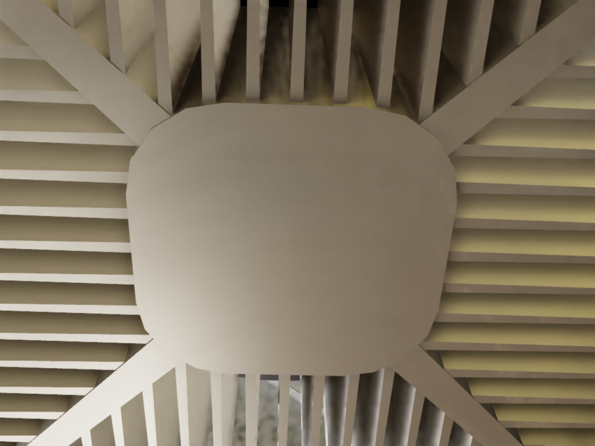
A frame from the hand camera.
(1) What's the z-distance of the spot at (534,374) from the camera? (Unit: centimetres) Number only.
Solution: 7
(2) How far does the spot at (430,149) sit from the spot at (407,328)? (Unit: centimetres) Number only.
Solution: 2
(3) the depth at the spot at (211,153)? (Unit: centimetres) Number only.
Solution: 6
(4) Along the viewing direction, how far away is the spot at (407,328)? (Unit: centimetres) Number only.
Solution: 7
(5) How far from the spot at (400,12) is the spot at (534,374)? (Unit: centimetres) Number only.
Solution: 4
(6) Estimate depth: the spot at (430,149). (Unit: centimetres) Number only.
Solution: 6
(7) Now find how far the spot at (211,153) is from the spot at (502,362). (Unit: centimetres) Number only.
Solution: 4
